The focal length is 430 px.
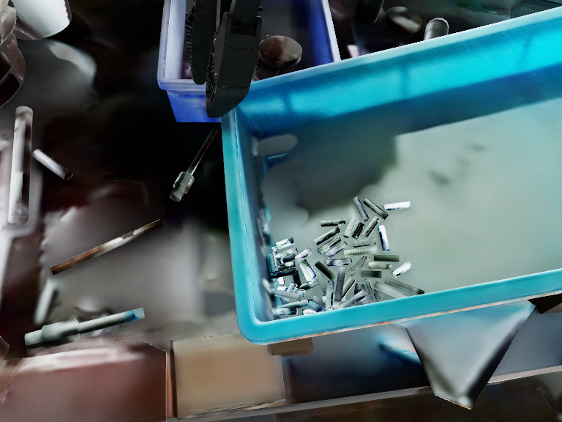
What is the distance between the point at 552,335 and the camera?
417 mm

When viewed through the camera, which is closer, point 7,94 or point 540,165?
point 540,165

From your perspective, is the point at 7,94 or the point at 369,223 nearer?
the point at 369,223

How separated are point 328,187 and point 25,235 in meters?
0.286

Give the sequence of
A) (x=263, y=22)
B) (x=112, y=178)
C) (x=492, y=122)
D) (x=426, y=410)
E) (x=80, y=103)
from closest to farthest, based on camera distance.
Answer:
(x=492, y=122) → (x=112, y=178) → (x=80, y=103) → (x=263, y=22) → (x=426, y=410)

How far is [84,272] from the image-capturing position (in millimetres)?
381

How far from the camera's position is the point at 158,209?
0.430 meters

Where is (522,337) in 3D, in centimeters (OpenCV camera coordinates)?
(23.3, 12.2, 41.2)

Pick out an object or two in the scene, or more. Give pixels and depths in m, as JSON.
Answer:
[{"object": "stepped metal shaft", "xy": [74, 328], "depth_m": 0.336}, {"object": "long metal rod", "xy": [23, 118], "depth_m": 0.449}, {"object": "metal disc", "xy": [395, 19], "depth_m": 0.678}]

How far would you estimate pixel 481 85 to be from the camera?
435 mm

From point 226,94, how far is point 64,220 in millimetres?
209

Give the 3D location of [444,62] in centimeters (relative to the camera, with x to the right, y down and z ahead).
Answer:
(15.9, -14.4, 41.4)

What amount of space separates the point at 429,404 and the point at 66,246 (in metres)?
0.862

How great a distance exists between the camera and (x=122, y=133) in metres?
0.478

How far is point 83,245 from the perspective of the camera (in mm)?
396

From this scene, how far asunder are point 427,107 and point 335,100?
0.309 ft

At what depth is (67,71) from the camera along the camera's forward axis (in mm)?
520

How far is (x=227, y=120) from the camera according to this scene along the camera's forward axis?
0.404 metres
